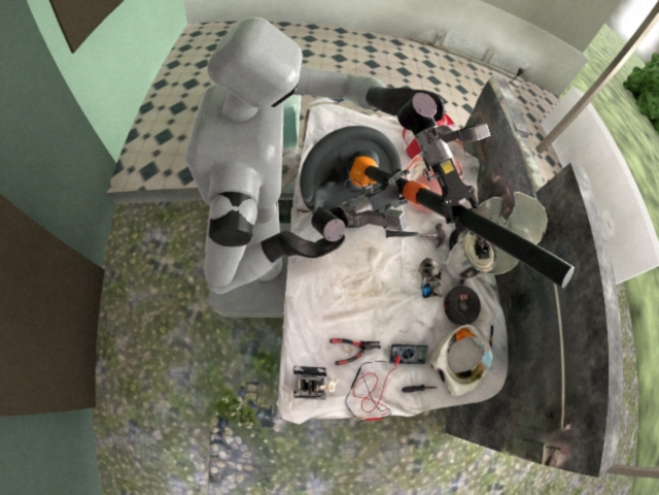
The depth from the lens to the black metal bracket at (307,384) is 831 mm.
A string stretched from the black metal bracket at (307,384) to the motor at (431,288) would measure 557 mm.
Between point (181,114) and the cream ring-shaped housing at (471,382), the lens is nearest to the cream ring-shaped housing at (471,382).
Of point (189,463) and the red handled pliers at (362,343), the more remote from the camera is point (189,463).
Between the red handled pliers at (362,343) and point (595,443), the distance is 909 mm.
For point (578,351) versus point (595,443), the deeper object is point (578,351).
